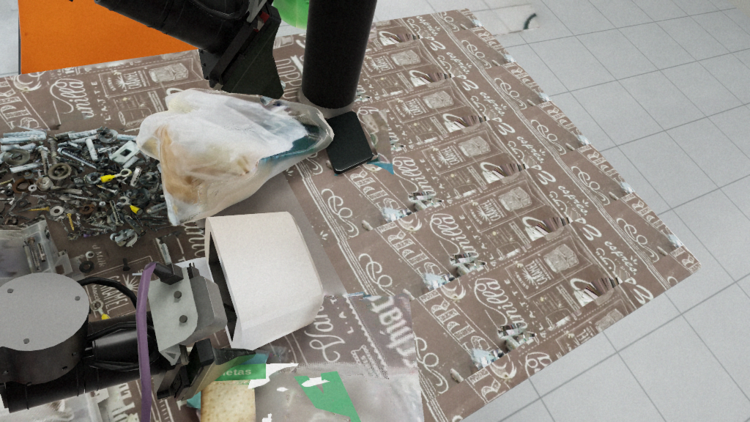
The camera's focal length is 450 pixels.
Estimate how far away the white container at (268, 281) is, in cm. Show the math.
True size: about 14.2 cm
Opposite edges: (247, 214), (282, 336)
Size in pixels = sqrt((282 - 247)^2 + (336 - 214)^2) = 127 px
Depth = focal length * true size / size in pixels = 450 * 14.2 / 127 = 50.3 cm
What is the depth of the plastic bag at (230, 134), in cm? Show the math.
True size: about 21.1 cm
Opposite edges: (161, 169), (297, 102)
Size in pixels = sqrt((297 - 161)^2 + (169 - 102)^2) = 152 px
Depth = focal length * true size / size in pixels = 450 * 21.1 / 152 = 62.5 cm
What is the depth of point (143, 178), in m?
0.607
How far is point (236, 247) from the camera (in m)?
0.485
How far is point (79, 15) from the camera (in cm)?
119.8
